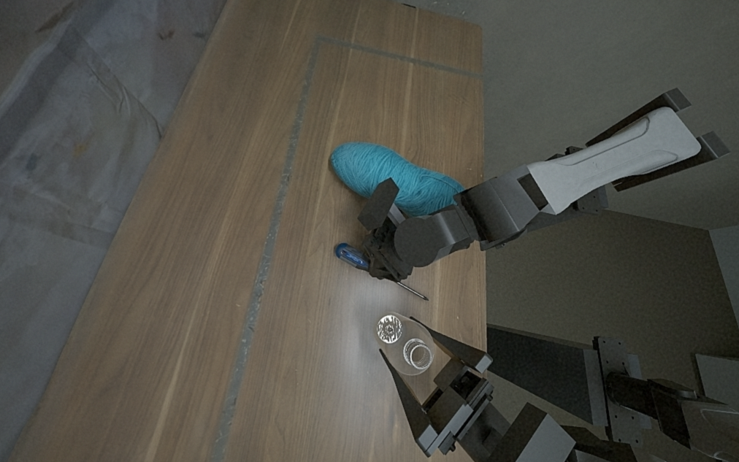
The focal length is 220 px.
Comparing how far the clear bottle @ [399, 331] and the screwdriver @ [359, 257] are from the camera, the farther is the screwdriver.
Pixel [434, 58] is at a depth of 65.2 cm.
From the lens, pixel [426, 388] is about 42.4 cm away.
